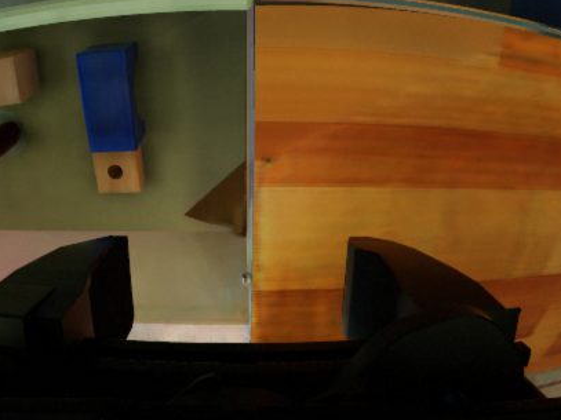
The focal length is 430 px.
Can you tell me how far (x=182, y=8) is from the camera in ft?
0.472

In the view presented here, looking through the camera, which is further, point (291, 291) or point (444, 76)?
point (291, 291)

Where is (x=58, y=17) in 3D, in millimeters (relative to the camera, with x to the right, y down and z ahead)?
(-84, -76, 137)

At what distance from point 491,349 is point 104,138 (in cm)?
22.9

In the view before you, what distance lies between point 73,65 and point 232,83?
0.331 ft

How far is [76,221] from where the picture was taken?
0.290m

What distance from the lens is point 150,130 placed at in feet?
0.853

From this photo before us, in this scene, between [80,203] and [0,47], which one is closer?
[0,47]

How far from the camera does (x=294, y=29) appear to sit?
0.151 m

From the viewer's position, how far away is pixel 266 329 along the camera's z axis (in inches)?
9.13

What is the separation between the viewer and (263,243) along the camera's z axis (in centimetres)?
20.0

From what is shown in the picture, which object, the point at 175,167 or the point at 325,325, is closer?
the point at 325,325

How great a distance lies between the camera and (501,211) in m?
0.204

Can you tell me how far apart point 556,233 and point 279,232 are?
0.165 m

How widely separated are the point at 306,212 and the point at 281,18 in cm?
8.6

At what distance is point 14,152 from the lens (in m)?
0.255

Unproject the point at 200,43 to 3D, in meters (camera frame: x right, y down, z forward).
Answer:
(-0.046, -0.099, 0.235)
